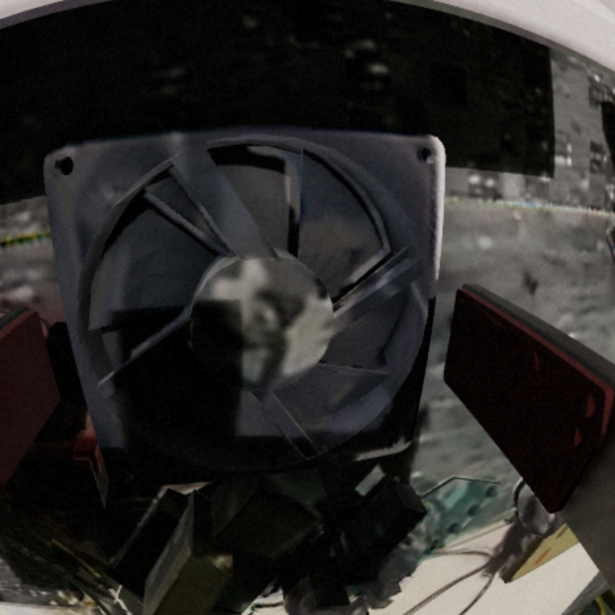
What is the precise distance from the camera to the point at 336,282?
9.9 cm

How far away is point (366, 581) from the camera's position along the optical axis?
149 millimetres

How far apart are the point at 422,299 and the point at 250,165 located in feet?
0.16

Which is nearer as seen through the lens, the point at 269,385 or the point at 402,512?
the point at 269,385

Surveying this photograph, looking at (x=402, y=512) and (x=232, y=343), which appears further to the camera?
(x=402, y=512)

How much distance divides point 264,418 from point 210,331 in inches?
1.15

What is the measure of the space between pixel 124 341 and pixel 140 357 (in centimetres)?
1.4

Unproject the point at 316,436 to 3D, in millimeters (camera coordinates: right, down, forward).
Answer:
(3, 35, 104)

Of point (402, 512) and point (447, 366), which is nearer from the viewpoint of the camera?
point (447, 366)

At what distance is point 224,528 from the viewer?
9.3 centimetres

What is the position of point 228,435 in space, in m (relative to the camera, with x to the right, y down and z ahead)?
(-0.021, 0.034, 0.100)

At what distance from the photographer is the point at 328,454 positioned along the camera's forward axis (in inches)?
3.86

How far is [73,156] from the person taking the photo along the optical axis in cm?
6.0

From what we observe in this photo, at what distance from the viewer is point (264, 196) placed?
8.4 cm

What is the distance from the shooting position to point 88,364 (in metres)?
0.07

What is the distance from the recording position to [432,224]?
84 mm
